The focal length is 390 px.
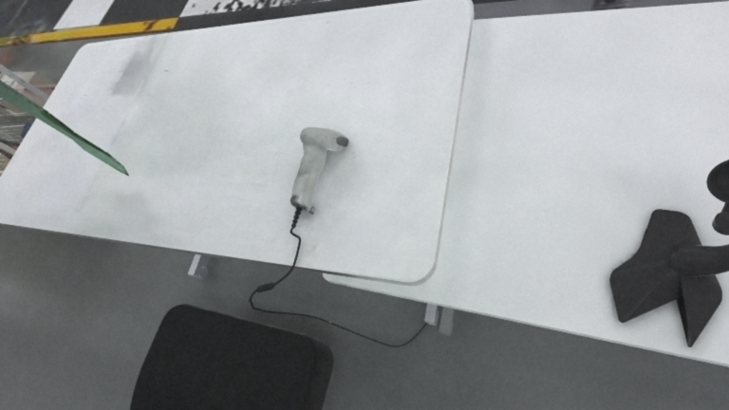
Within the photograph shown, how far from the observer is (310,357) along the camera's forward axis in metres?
1.043

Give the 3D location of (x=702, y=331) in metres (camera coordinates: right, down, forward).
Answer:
(0.421, 0.158, 0.480)

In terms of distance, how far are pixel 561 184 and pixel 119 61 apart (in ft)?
3.922

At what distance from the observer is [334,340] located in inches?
53.08

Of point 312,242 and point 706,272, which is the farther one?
point 312,242

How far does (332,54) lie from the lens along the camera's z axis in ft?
2.751

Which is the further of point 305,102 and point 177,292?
point 177,292

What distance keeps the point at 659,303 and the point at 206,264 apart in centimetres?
157.4

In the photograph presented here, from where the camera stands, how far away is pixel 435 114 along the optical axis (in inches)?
27.13

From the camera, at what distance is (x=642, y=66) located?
0.650 metres

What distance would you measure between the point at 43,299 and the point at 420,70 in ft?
7.010

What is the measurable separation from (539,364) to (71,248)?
2178mm

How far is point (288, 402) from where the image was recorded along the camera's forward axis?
1.006m

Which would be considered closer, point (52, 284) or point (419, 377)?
point (419, 377)

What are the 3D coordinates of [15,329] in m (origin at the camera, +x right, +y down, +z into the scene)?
(-1.666, 0.596, 1.845)

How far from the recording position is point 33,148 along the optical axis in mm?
1061

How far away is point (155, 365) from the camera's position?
118.1 cm
